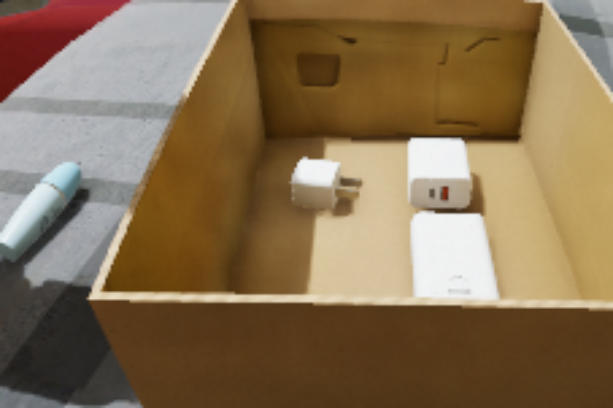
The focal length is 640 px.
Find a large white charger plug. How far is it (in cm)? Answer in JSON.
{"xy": [433, 163], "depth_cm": 40.1}
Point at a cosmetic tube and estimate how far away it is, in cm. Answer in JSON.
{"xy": [44, 198], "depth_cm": 41.4}
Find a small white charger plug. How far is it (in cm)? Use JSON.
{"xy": [311, 187], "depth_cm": 40.0}
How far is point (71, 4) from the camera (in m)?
1.27
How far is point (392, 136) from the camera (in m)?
0.48
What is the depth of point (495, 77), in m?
0.44
